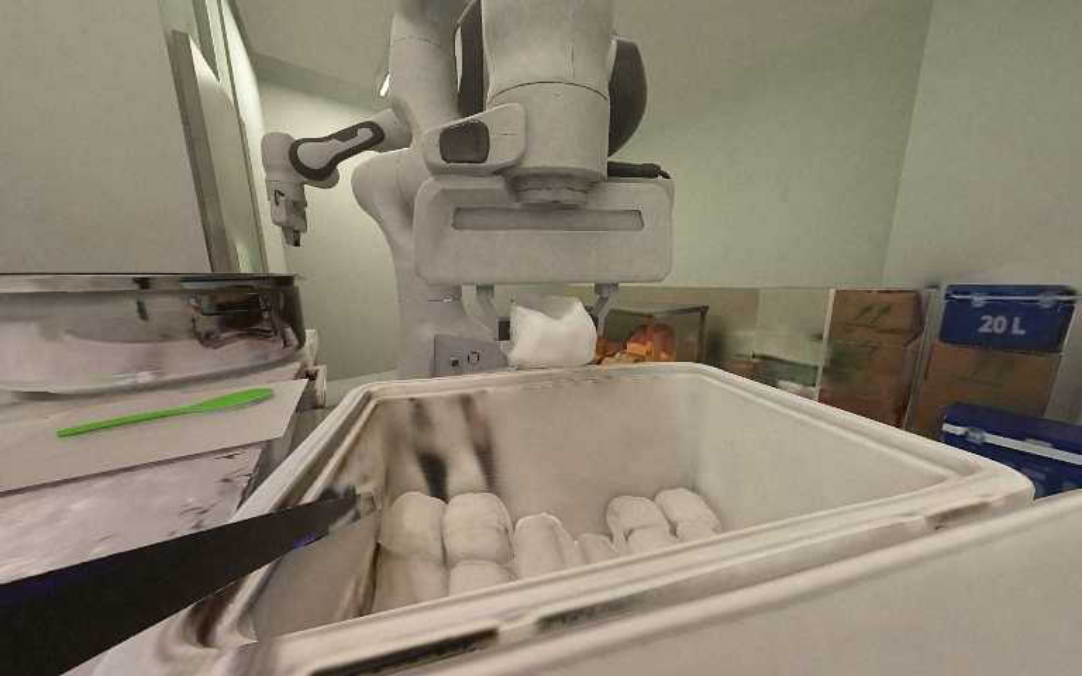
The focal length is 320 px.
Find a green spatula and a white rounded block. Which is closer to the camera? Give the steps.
Green spatula: pixel (212, 403), depth ~ 49.2 cm
White rounded block: pixel (555, 340), depth ~ 22.8 cm
Compare the depths: 22.8 < 49.2
Answer: white rounded block
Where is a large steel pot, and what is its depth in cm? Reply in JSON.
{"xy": [130, 338], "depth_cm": 53.7}
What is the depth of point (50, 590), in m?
0.063
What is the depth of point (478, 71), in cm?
23.5
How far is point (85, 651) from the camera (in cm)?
6.5
